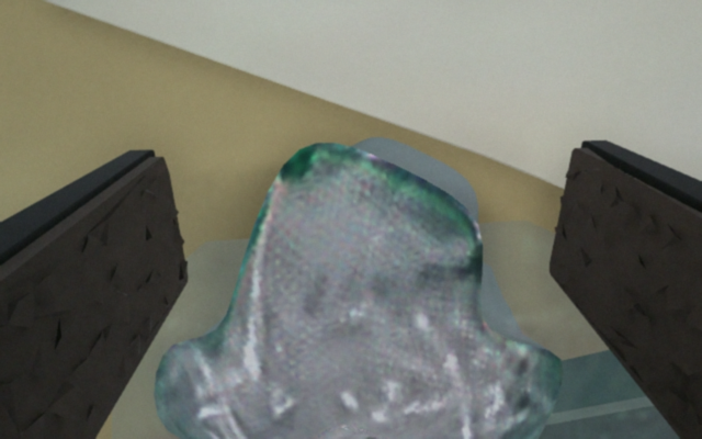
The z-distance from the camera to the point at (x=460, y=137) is 9 cm.
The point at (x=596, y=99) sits 9 cm from the camera.
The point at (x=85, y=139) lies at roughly 9 cm from the camera.
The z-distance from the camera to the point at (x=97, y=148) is 9 cm.
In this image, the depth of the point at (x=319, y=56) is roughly 9 cm.
